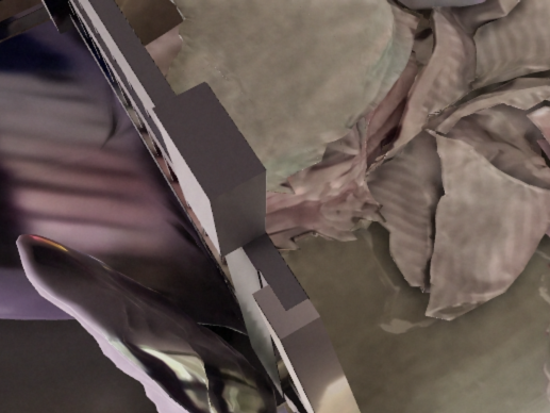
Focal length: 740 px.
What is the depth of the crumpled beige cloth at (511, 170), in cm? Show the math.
Actual size ≈ 12.5 cm
Edges: (473, 99), (545, 232)
Size in pixels = √((545 − 473)² + (232 − 99)²) = 151 px
Depth = focal length × actual size / size in pixels = 740 × 12.5 / 151 = 61.3 cm
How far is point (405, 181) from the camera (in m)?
0.614
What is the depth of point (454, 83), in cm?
62.4
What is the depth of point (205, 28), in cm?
54.5
